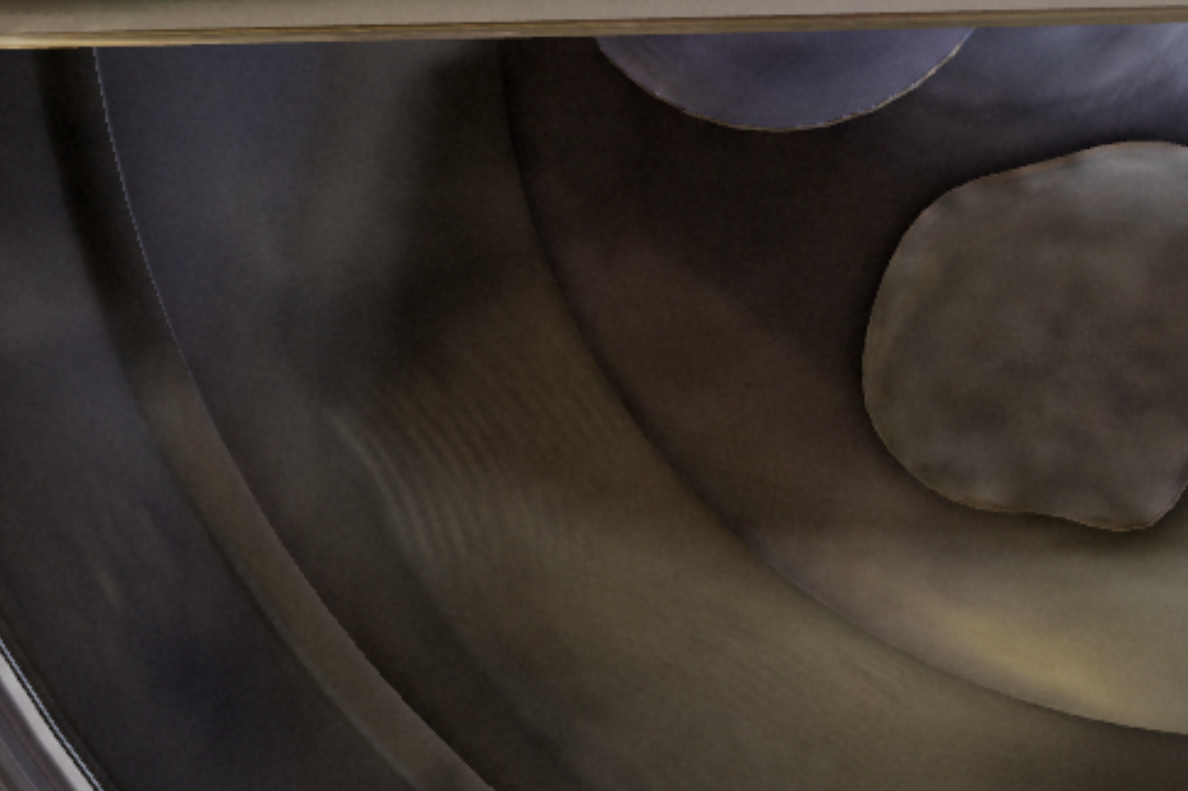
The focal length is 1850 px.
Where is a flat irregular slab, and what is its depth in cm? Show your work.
Location: (1086, 309)
Edges: (1045, 162), (1142, 526)
Size in pixels = √((1142 - 1045)² + (526 - 162)²) = 377 px
Real size ≈ 11.3 cm
Depth = focal length × real size / size in pixels = 1850 × 11.3 / 377 = 55.5 cm
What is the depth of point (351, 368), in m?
0.439
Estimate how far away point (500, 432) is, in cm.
49.8
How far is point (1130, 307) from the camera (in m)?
0.550
